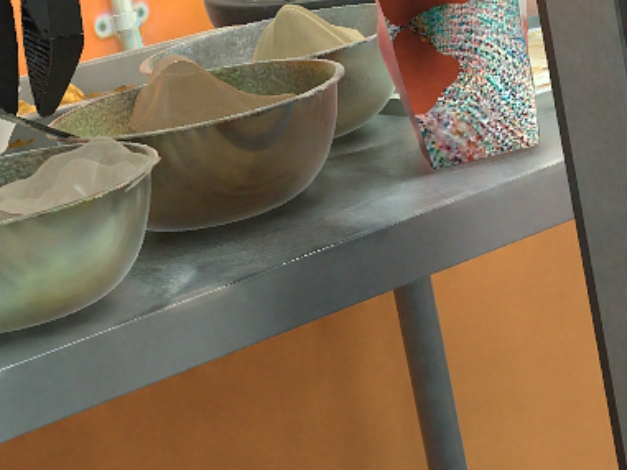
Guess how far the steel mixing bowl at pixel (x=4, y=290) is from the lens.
It's about 4.3ft away.
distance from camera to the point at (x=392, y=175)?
It's about 5.1ft away.
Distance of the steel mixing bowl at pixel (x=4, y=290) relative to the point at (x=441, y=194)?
Around 1.0ft.
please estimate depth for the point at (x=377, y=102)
5.5ft, roughly.
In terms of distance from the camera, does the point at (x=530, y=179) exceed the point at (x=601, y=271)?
Yes.
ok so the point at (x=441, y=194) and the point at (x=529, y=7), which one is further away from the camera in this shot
The point at (x=529, y=7) is farther.
